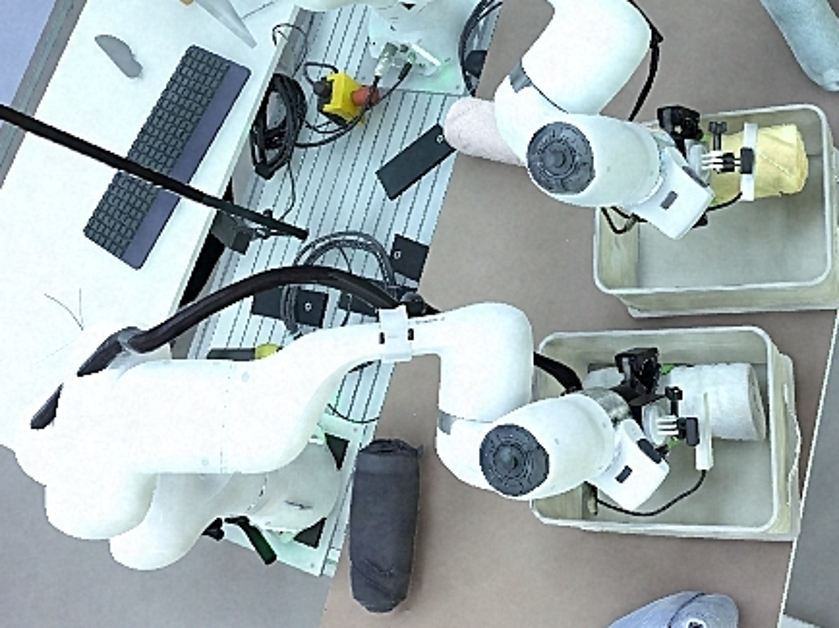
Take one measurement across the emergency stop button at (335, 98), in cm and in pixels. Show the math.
Real span ≈ 8.6 cm
Opposite edges: (326, 117), (347, 75)
Span in the image = √((347 − 326)² + (117 − 75)²) = 47 px
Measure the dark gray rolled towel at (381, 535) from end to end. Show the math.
Real span ≈ 22.0 cm
Opposite edges: (375, 612), (389, 438)
Span in the image = √((389 − 375)² + (612 − 438)²) = 175 px
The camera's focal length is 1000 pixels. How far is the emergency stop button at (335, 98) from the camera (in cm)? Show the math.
Distance = focal length × real span / span in the image = 1000 × 8.6 / 47 = 183.0 cm
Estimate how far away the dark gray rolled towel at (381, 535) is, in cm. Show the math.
Distance = focal length × real span / span in the image = 1000 × 22.0 / 175 = 125.7 cm
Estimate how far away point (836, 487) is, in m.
1.975
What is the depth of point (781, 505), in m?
1.089
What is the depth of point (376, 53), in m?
1.854
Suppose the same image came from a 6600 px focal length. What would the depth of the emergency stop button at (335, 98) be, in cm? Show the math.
Distance = focal length × real span / span in the image = 6600 × 8.6 / 47 = 1207.7 cm
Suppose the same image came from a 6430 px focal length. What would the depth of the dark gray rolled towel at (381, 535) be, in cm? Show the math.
Distance = focal length × real span / span in the image = 6430 × 22.0 / 175 = 808.3 cm
